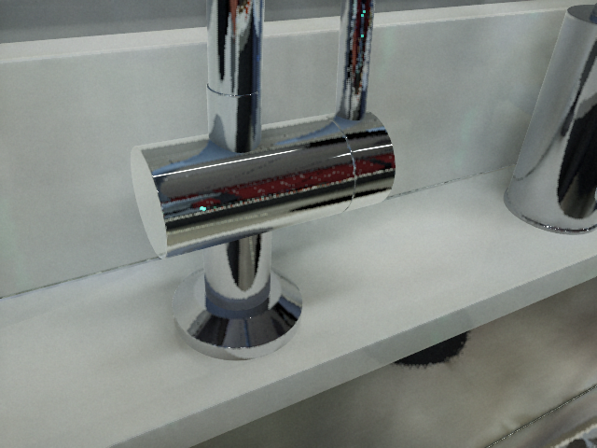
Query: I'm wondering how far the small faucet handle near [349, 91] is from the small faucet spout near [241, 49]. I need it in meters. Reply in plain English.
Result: Going straight from the small faucet spout near [241, 49] to the small faucet handle near [349, 91] covers 0.052 meters.
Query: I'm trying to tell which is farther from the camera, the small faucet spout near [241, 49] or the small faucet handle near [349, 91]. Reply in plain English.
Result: Out of the small faucet spout near [241, 49] and the small faucet handle near [349, 91], the one further from the camera is the small faucet handle.
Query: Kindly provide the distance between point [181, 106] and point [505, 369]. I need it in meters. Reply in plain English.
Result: Point [181, 106] and point [505, 369] sit about 0.239 meters from each other.
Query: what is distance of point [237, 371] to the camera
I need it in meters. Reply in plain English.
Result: Point [237, 371] has a depth from the camera of 0.209 meters.
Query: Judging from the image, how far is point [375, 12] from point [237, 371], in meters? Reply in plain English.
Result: Measured in 3D, the distance from point [375, 12] to point [237, 371] is 0.184 meters.
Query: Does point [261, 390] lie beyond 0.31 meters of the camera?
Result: no
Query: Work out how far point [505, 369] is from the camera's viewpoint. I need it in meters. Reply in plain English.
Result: The range from the camera to point [505, 369] is 0.322 meters.
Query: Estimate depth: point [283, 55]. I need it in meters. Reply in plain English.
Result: Point [283, 55] has a depth from the camera of 0.236 meters.
